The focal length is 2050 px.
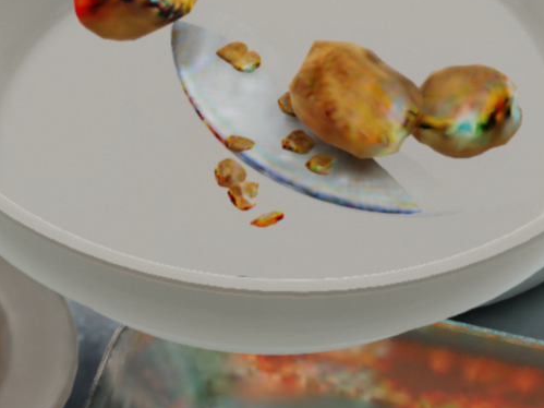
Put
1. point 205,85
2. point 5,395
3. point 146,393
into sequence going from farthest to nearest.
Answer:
point 205,85 > point 146,393 > point 5,395

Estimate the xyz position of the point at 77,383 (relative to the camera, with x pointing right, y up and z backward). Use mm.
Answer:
(-42, -39, -449)

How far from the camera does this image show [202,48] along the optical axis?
0.466 meters

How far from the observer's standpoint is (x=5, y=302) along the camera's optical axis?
1.322 ft

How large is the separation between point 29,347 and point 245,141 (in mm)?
77

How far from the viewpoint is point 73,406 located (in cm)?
44.5

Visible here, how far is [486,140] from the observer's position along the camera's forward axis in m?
0.438

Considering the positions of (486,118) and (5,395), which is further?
(486,118)

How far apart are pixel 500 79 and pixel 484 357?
6.0cm

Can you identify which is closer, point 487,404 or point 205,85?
point 487,404

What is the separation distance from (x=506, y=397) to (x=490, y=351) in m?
0.010

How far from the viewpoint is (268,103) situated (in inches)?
17.89

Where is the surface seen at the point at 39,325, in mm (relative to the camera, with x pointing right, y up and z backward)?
(-45, -24, -399)

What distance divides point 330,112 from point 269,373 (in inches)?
2.21

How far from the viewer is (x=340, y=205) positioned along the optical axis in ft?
1.432

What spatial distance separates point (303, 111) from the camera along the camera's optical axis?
44.0 cm

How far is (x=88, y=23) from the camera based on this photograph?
457mm

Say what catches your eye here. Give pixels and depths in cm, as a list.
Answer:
- white crescent (208, 79): 45.9 cm
